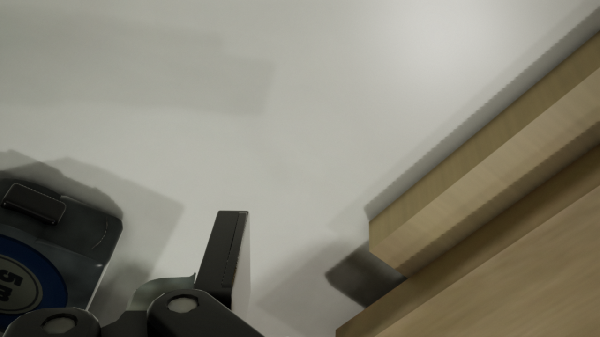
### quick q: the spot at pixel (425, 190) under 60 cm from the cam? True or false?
True

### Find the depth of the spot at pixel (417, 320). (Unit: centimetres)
About 26.0 cm

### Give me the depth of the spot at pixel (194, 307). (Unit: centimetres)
About 11.1 cm

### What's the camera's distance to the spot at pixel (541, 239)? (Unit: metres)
About 0.233 m

